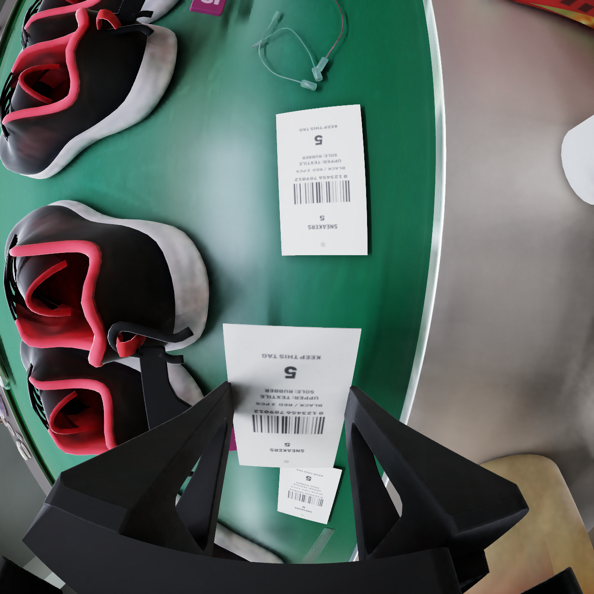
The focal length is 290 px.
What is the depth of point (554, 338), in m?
0.107
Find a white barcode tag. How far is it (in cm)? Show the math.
Pixel: (282, 388)
Edge pixels: (232, 394), (347, 398)
Apparent span = √((347 − 232)² + (398 − 394)²) = 115 px
Real span ≈ 4.5 cm
Depth = focal length × real span / apparent span = 290 × 4.5 / 115 = 11.3 cm
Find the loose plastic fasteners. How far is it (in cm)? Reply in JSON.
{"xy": [312, 87], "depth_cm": 12.9}
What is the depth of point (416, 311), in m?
0.147
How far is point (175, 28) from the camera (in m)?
0.143
